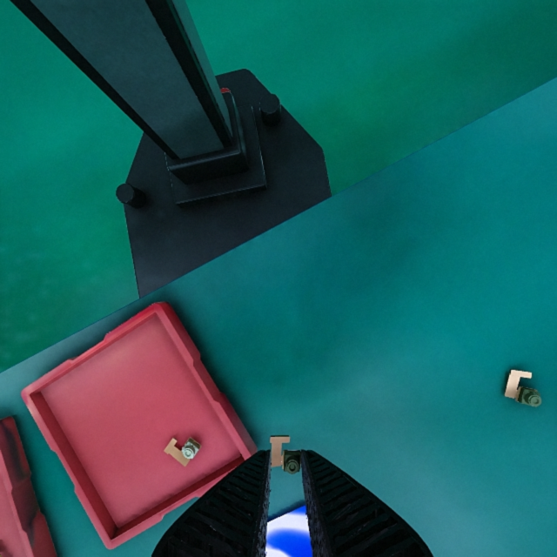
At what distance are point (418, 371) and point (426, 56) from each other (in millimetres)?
1263

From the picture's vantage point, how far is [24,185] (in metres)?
0.951

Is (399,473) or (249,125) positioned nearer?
(399,473)

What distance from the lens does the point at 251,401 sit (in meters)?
0.124

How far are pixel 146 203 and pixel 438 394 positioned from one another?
0.725m

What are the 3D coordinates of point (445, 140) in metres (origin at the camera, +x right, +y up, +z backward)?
(0.091, 0.075, -0.117)

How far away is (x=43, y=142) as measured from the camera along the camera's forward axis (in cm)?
94.6

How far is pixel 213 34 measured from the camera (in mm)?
895

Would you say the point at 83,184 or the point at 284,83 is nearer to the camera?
the point at 284,83

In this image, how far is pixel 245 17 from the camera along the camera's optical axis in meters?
0.885

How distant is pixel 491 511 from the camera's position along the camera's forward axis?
115 millimetres

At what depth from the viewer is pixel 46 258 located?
3.090ft

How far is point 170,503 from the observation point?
11.8 centimetres

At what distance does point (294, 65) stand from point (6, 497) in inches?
49.55

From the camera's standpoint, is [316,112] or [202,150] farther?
[316,112]

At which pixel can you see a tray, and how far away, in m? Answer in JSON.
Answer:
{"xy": [108, 452], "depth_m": 0.124}

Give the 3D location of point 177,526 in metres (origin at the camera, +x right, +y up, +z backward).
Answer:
(-0.029, -0.071, -0.062)

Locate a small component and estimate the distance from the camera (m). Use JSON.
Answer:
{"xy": [523, 395], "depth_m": 0.110}

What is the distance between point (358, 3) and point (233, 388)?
55.48 inches
